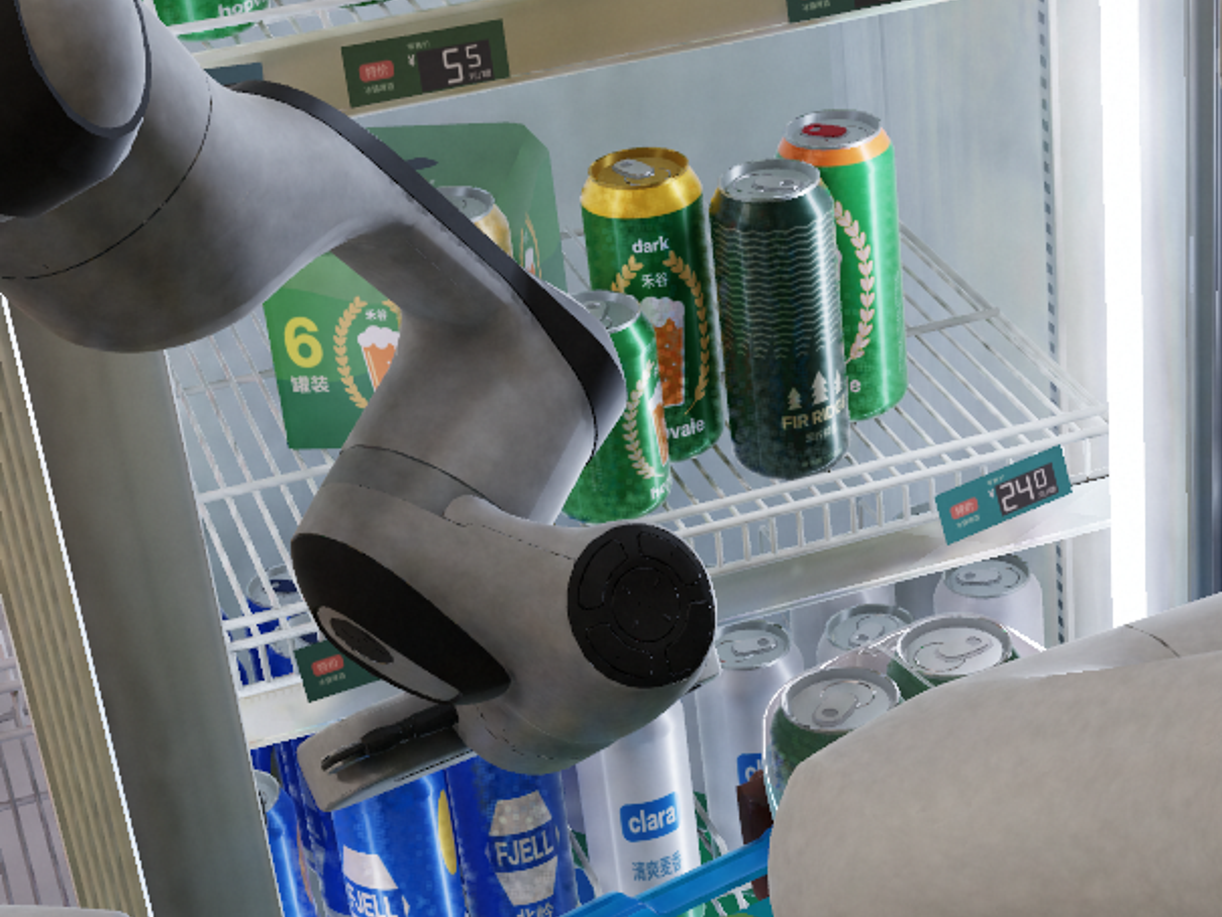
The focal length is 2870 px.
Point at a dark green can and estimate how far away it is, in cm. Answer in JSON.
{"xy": [796, 360], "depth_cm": 152.8}
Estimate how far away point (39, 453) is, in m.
1.255
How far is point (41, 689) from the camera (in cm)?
130.8
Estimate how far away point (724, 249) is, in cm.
150.8
